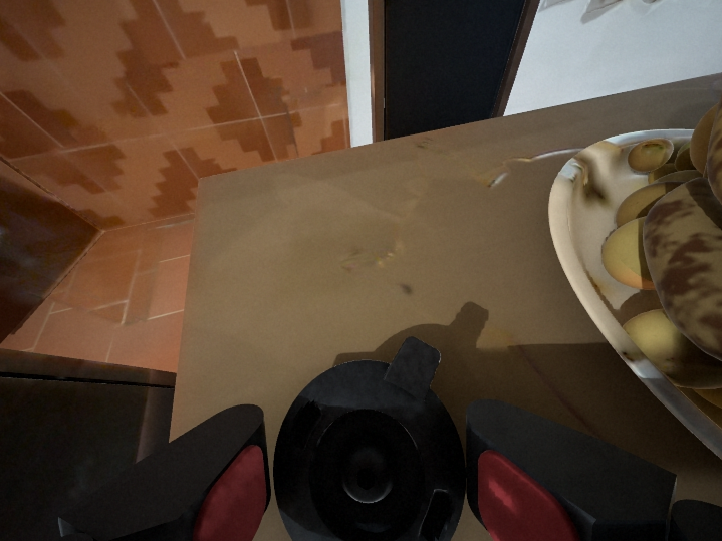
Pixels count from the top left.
For this image, determine the depth of the black carafe lid @ (372, 441). 4.2 inches
What is the distance between the camera and the surface at (585, 537)? 2.4 inches
Tell me: the surface at (450, 87) or the surface at (345, 397), which is nearer the camera? the surface at (345, 397)
If I'm looking through this camera, how far away is the surface at (37, 522)? 7.5 inches
Which has more distance from the camera: the surface at (322, 502) or the surface at (437, 55)? the surface at (437, 55)
What's the distance from my viewpoint to the surface at (194, 478)? 3.1 inches
How far is it from the surface at (450, 87) over to the black carafe lid @ (372, 441)? 25.0 inches
Using depth, how far is the surface at (585, 537) from the surface at (345, 397)? 3.2 inches
